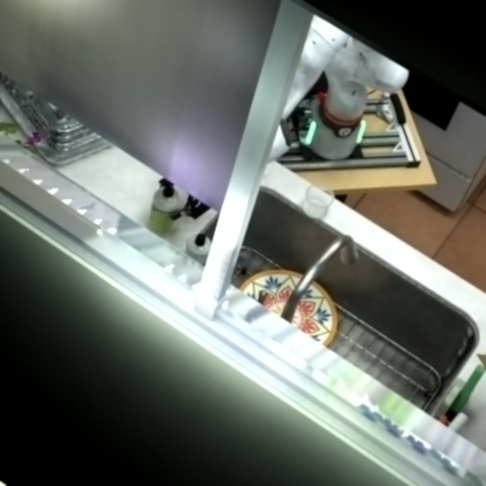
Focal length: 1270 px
I'm about to grab the clear plastic cup at (316, 197). How wide is it? I need it in feet. Tell me briefly. -> The breadth of the clear plastic cup at (316, 197) is about 0.2 ft.
